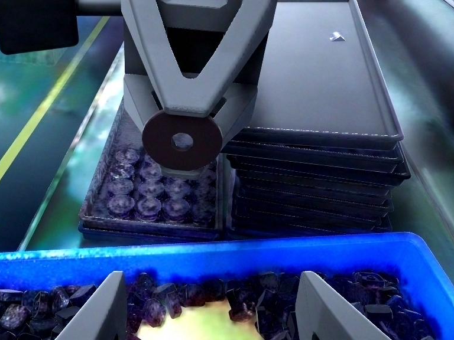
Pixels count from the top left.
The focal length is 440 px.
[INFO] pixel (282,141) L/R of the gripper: right
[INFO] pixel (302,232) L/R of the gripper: right
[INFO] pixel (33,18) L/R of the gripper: left
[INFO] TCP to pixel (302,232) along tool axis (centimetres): 27
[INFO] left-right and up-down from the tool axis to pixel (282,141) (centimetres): 7 to the right / 7 down
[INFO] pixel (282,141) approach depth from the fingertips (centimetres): 22
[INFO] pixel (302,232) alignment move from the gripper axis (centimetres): 11 to the right / 20 down
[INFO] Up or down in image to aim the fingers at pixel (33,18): up
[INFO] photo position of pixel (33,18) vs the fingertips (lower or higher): higher
